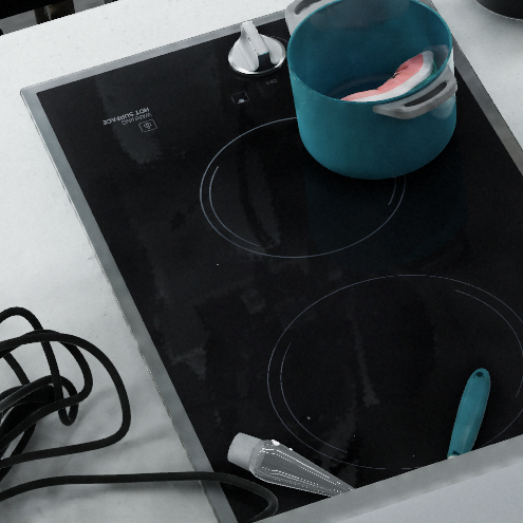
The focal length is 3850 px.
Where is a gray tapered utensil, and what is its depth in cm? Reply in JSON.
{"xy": [272, 461], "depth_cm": 241.7}
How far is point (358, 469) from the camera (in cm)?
243.5
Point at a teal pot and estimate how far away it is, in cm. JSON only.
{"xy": [358, 36], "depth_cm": 268.4}
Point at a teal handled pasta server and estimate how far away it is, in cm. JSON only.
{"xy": [478, 384], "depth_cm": 246.6}
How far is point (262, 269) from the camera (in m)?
2.582
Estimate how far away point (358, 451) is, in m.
2.447
